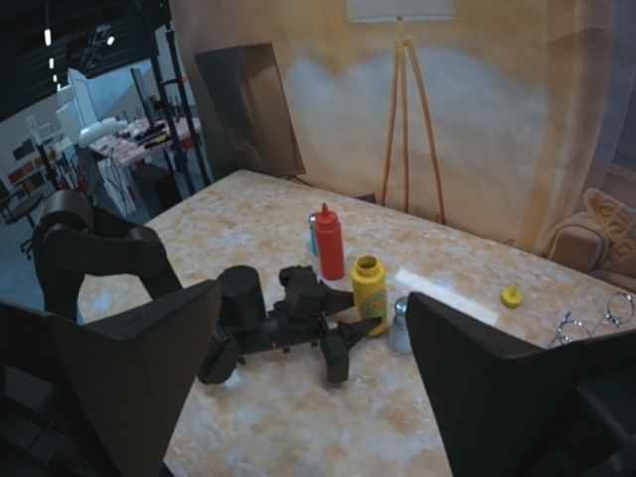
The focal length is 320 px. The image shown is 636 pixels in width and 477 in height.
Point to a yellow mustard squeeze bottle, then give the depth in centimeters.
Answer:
(368, 278), 39.8 centimeters

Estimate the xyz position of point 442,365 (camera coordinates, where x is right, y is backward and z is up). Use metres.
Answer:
(0.035, -0.079, -0.036)

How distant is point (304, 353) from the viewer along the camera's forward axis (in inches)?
18.27

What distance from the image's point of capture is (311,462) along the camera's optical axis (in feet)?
1.060

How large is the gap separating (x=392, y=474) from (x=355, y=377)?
153 millimetres

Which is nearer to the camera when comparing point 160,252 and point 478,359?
point 478,359

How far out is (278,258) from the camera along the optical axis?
66.0cm

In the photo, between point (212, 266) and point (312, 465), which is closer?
point (312, 465)

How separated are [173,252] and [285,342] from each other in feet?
1.512

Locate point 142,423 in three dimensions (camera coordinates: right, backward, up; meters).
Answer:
(-0.040, -0.056, -0.042)

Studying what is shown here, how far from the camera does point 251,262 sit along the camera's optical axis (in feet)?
2.165

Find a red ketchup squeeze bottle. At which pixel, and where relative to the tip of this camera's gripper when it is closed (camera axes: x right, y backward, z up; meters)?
(335, 251), offset (0.031, -0.436, -0.001)

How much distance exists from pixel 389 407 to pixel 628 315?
1.651 ft

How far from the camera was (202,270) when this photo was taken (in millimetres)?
657

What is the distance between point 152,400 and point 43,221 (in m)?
0.221

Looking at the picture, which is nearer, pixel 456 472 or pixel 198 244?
pixel 456 472

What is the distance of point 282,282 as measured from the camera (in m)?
0.422

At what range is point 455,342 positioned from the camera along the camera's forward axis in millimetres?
74

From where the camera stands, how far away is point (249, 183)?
38.99 inches
